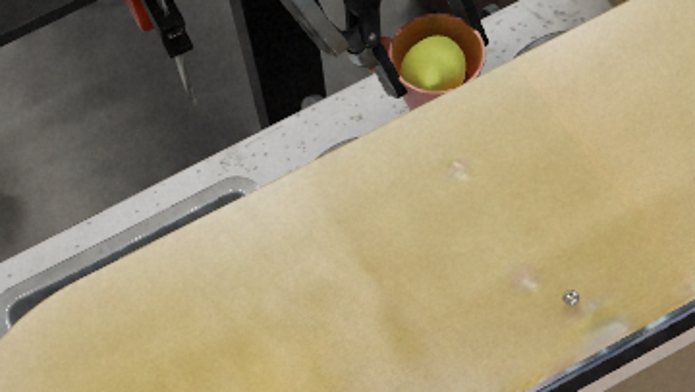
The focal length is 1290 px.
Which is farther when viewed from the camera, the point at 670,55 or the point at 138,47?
the point at 138,47

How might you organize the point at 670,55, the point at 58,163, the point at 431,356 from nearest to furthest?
the point at 431,356, the point at 670,55, the point at 58,163

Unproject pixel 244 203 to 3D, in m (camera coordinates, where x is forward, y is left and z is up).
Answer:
(0.638, 0.051, -0.004)

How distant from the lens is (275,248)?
62.9 centimetres

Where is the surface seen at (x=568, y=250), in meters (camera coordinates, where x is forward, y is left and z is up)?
(0.625, -0.106, -0.026)

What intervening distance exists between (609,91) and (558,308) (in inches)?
4.63

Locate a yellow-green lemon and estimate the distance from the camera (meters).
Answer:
[446, 64], 0.770 meters

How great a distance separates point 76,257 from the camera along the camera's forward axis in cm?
108.0

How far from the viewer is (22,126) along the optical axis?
175.5cm

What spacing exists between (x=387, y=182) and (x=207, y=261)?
0.097 meters

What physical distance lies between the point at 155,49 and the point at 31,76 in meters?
0.178

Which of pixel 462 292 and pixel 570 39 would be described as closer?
pixel 462 292

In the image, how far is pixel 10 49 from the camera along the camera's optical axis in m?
1.802

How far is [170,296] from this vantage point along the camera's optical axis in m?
0.621

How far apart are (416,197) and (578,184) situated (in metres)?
0.079

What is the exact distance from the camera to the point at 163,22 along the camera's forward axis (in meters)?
1.054

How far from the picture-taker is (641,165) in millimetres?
640

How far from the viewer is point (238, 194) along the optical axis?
109.9cm
